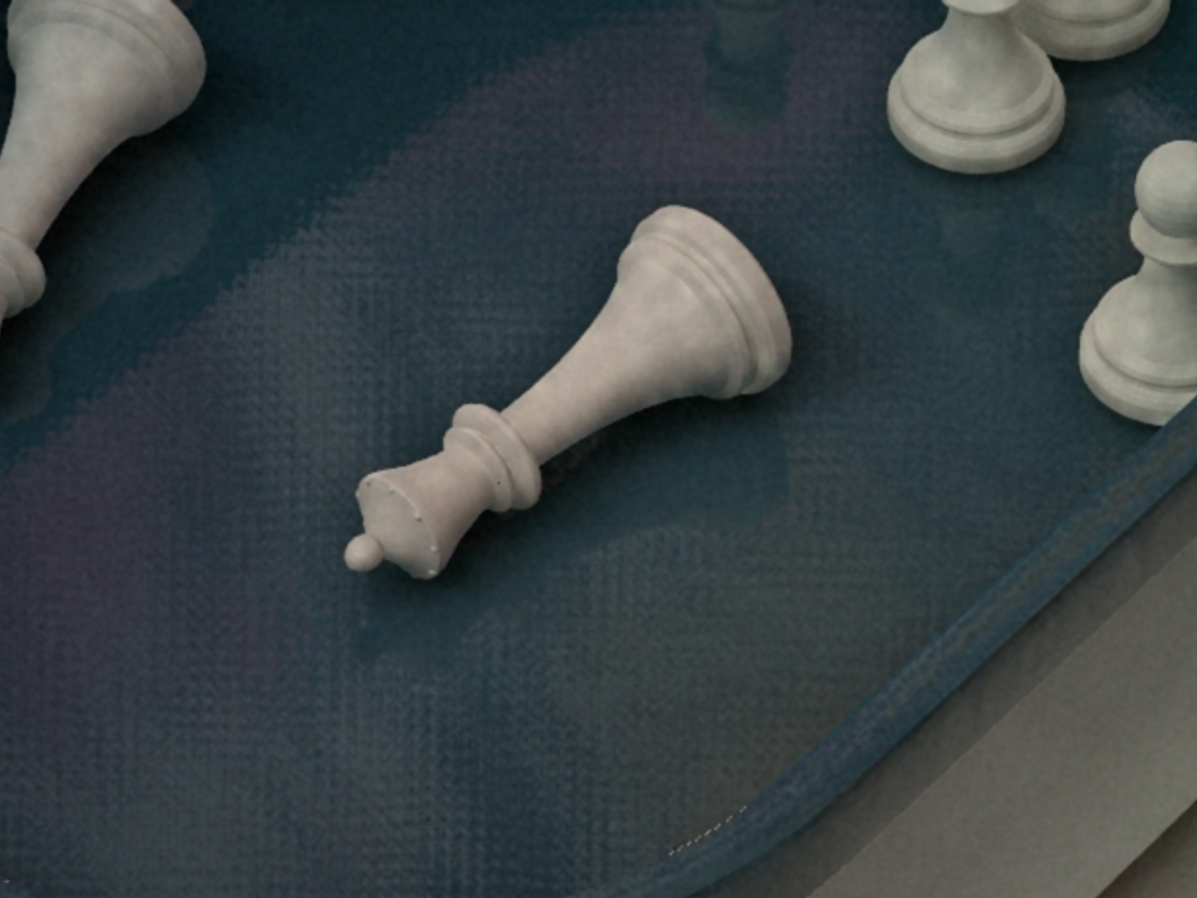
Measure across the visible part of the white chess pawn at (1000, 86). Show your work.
Physical size ≈ 1.6 cm
Opposite edges: (888, 86), (1062, 86)
Size in the image = 1062 - 888 = 174 px
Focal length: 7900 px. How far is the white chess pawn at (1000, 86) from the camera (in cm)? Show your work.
Distance = focal length * physical size / size in the image = 7900 * 1.6 / 174 = 72.6 cm
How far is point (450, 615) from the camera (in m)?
0.676
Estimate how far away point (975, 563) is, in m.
0.681
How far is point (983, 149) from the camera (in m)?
0.713
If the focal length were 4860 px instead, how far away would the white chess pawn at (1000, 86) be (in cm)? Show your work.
Distance = focal length * physical size / size in the image = 4860 * 1.6 / 174 = 44.7 cm
